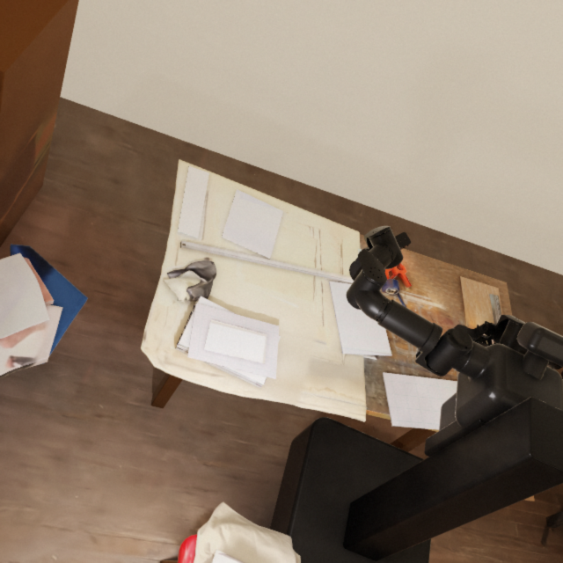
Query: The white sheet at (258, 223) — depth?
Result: approximately 2.57 m
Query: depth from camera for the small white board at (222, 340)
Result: approximately 2.17 m
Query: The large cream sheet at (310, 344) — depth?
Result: approximately 2.37 m
